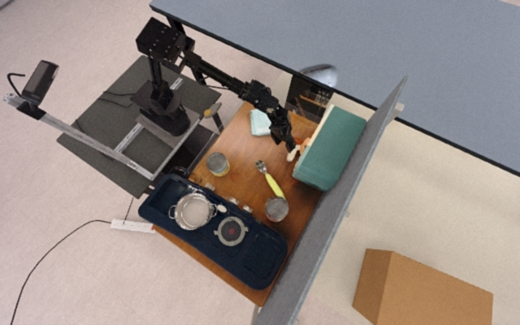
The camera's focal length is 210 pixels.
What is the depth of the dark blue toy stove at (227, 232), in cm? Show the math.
Physical size ~ 44.1 cm
Edges: (156, 186), (280, 267)
Size in pixels = sqrt((280 - 156)**2 + (267 - 186)**2) = 148 px
Depth = focal length * physical size / size in pixels = 210 * 44.1 / 148 = 62.6 cm
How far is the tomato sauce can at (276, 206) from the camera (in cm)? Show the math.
Physical size ~ 7.0 cm
Edges: (276, 196), (276, 221)
Size in pixels = 221 - 196 = 25 px
Depth = focal length * physical size / size in pixels = 210 * 7.0 / 25 = 58.8 cm
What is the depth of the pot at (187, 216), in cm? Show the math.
Physical size ~ 10.1 cm
Edges: (178, 224), (207, 199)
Size in pixels = sqrt((207 - 178)**2 + (224 - 199)**2) = 38 px
Depth = focal length * physical size / size in pixels = 210 * 10.1 / 38 = 55.8 cm
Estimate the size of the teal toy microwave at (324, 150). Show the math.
Physical size ~ 23.7 cm
Edges: (308, 184), (345, 110)
Size in pixels = sqrt((345 - 308)**2 + (184 - 110)**2) = 83 px
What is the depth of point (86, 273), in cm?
124.0
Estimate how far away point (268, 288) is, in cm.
57.7
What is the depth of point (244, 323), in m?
1.117
